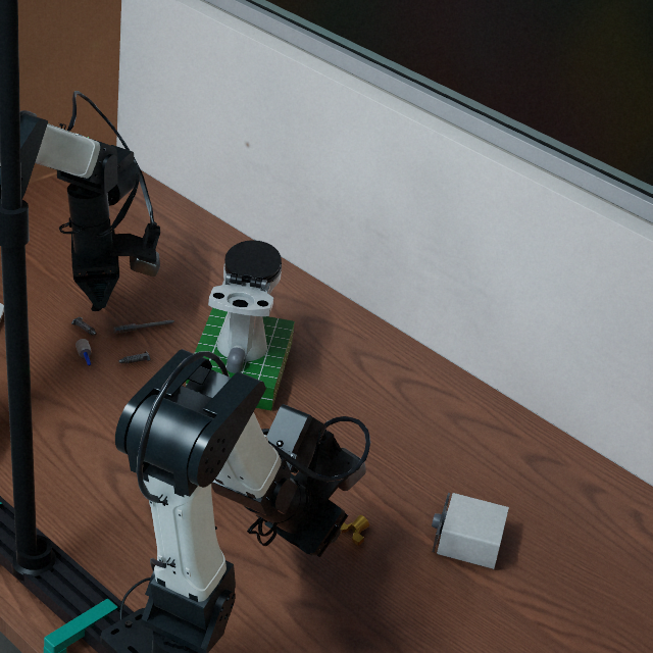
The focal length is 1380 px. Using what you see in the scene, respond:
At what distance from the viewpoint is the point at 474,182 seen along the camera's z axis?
2021mm

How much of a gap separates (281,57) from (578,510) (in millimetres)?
863

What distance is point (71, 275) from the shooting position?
88.91 inches

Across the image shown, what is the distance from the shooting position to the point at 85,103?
8.222 ft

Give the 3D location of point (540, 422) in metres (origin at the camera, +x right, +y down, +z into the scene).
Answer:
(0.321, 0.145, 2.072)

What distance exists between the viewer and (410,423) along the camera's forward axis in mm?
2033

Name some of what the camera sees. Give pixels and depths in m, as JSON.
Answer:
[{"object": "cistern", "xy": [482, 526], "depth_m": 1.791}, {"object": "cover", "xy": [264, 257], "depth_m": 2.028}]

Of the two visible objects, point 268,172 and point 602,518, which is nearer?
point 602,518

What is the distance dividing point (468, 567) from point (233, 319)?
504 mm

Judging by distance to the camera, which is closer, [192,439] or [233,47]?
[192,439]

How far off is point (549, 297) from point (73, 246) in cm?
70.2

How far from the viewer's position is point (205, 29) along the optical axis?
2.325 meters

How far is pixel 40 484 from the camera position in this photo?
72.08 inches

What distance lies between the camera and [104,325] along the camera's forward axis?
2.151m

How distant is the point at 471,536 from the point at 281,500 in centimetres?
35.7

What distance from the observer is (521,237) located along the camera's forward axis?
1993mm

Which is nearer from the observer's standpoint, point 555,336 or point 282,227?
point 555,336

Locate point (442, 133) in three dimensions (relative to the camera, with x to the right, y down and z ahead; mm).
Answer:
(171, -286, 2040)
